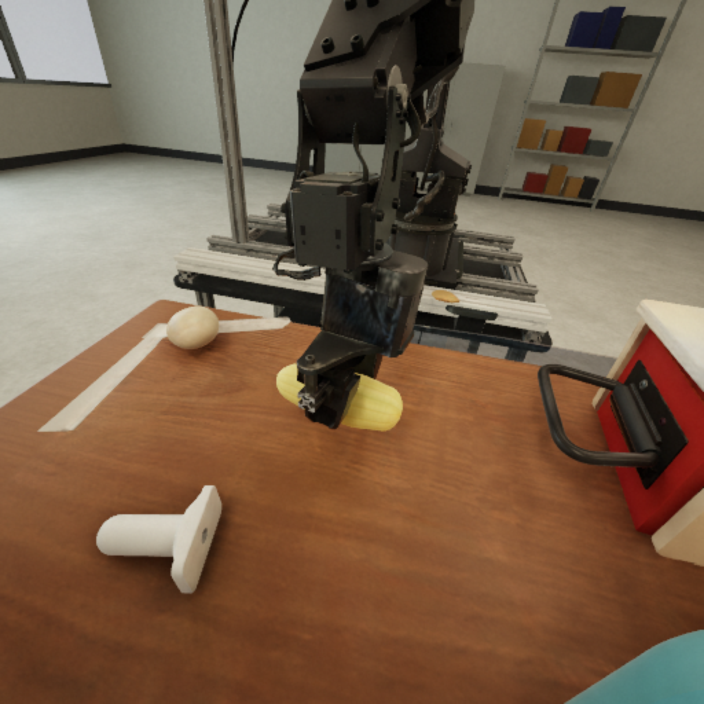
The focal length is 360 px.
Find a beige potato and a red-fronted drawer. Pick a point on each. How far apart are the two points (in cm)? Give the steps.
Beige potato: at (184, 322), depth ≈ 32.4 cm
Red-fronted drawer: at (663, 421), depth ≈ 21.9 cm
Gap in the image plane ≈ 34.6 cm
Depth gap = 32.4 - 21.9 = 10.5 cm
Distance = √(gap in the image plane² + depth gap²) = √(34.6² + 10.5²) = 36.2 cm
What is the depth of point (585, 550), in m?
0.211
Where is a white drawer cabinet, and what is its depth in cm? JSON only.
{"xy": [667, 318], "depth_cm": 24.1}
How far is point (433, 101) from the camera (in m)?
0.212
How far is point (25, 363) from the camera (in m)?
1.291
